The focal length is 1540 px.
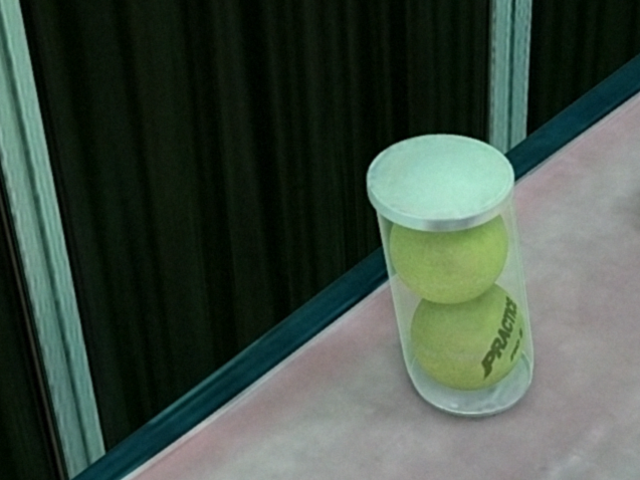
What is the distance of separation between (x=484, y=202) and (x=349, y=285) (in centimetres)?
19.0

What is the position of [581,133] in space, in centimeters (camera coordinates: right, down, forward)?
(18.6, -7.6, 109.5)

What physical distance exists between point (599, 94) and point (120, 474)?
1.582 ft

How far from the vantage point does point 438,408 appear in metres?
0.877

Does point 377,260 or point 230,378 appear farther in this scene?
point 377,260

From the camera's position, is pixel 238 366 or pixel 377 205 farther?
pixel 238 366

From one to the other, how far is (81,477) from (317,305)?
0.191 meters

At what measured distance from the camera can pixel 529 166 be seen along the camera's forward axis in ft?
3.499

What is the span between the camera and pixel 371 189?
0.818 m

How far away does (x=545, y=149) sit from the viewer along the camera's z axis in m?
1.082

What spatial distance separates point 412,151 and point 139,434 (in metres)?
0.224

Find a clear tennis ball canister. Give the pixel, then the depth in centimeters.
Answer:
(458, 303), 82.5 centimeters

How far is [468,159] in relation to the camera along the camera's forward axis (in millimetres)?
836

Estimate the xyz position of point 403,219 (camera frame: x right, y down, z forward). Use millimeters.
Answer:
(43, -11, 801)

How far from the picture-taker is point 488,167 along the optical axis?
82.9cm

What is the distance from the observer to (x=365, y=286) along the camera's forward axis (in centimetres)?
97.3

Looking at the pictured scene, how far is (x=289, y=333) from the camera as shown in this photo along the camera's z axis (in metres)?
0.942
